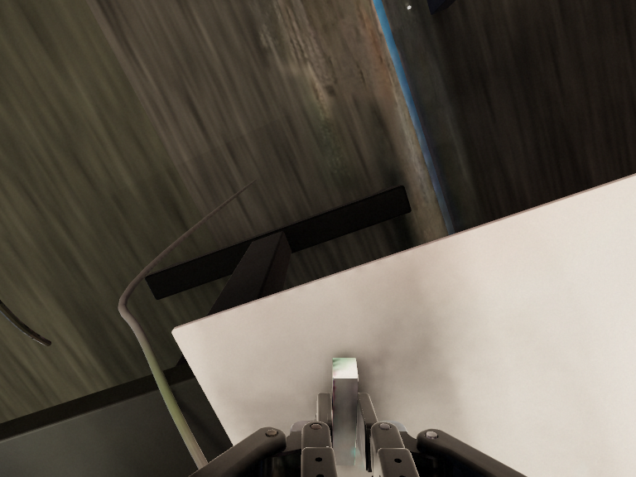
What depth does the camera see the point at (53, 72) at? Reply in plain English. I'd say 80.4cm.
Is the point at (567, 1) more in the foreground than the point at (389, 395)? No
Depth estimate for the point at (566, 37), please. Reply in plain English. That's 78.0cm.
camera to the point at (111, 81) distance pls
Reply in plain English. I'd say 80.9cm.
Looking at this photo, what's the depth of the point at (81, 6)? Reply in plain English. The camera is 76.5cm from the point at (81, 6).
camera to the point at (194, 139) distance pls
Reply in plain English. Looks like 84.6cm.
